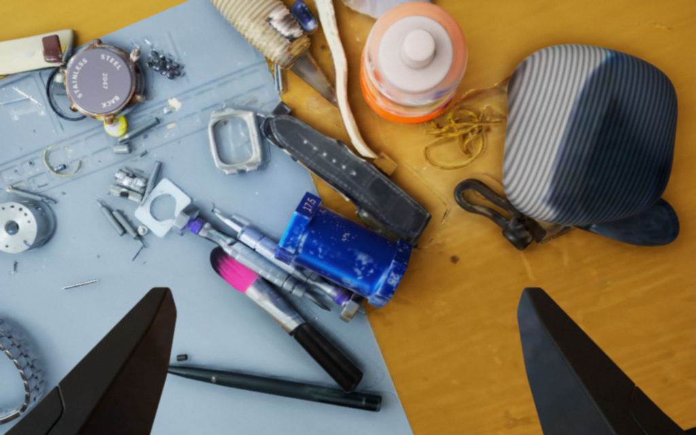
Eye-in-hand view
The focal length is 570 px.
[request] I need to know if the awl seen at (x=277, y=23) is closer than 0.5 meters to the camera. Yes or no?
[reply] Yes
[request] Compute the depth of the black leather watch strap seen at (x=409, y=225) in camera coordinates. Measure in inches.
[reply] 13.5 inches
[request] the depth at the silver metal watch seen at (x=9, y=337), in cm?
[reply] 36.0 centimeters
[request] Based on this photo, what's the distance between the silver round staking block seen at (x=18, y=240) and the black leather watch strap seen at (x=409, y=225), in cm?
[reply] 24.1 centimeters
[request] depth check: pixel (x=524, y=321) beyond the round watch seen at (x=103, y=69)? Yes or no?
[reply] No
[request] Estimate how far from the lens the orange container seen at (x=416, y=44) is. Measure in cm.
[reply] 24.8 centimeters
